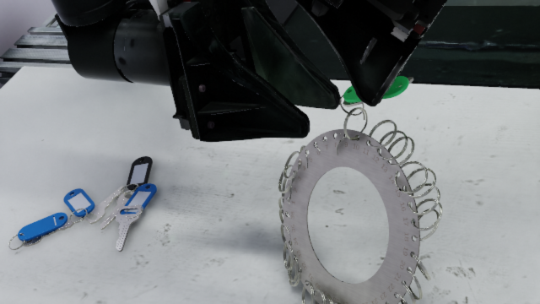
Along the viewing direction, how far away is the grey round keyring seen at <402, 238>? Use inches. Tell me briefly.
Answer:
About 24.8 inches from the camera.
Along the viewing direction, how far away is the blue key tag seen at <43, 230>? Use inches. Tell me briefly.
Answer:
About 34.3 inches from the camera.
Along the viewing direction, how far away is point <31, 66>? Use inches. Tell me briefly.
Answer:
About 45.6 inches from the camera.
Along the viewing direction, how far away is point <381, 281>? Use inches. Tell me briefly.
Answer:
About 25.5 inches from the camera.
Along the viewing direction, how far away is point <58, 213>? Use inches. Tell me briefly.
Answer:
About 34.9 inches from the camera.
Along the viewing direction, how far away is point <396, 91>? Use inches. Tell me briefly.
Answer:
About 23.8 inches from the camera.
